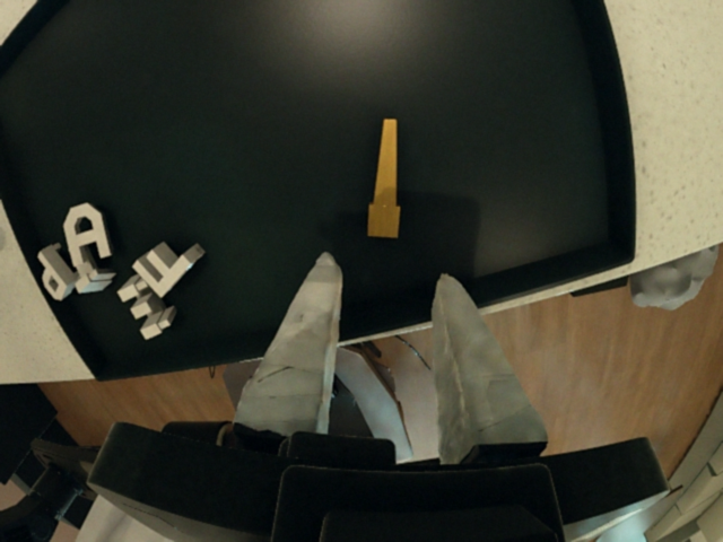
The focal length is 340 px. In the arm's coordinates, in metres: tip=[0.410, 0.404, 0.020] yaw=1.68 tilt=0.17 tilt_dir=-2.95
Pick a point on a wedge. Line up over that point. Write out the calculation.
Wedge: pixel (388, 210)
Spot straight below the gripper: (384, 234)
Gap right in the picture ≈ 0.000 m
Gap up in the picture ≈ 0.012 m
Picture right, in the arm's axes = (cos(yaw), sin(yaw)) = (cos(1.68), sin(1.68)) = (-0.109, 0.994)
Picture up, in the arm's axes = (-sin(yaw), cos(yaw)) = (-0.994, -0.109)
Move = gap right × picture right + gap up × picture up = 0.000 × (-0.109, 0.994) + 0.012 × (-0.994, -0.109) = (-0.012, -0.001) m
Goal = tip + move = (0.410, 0.404) + (-0.012, -0.001) = (0.398, 0.403) m
Distance to move = √((-0.012)² + (-0.001)²) = 0.012 m
Lined up to begin with (within 0.02 m)? 0.012 < 0.02, so yes
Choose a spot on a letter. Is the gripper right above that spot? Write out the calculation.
Letter: pixel (78, 239)
Spot straight below the gripper: (384, 234)
Gap right in the picture ≈ -0.157 m
Gap up in the picture ≈ -0.003 m
Picture right, in the arm's axes = (cos(yaw), sin(yaw)) = (cos(1.68), sin(1.68)) = (-0.109, 0.994)
Picture up, in the arm's axes = (-sin(yaw), cos(yaw)) = (-0.994, -0.109)
Move = gap right × picture right + gap up × picture up = -0.157 × (-0.109, 0.994) + (-0.003) × (-0.994, -0.109) = (0.020, -0.156) m
Goal = tip + move = (0.410, 0.404) + (0.020, -0.156) = (0.430, 0.248) m
Distance to move = √(0.020² + (-0.156)²) = 0.157 m
Lined up (within 0.02 m)? 0.157 ≥ 0.02, so no
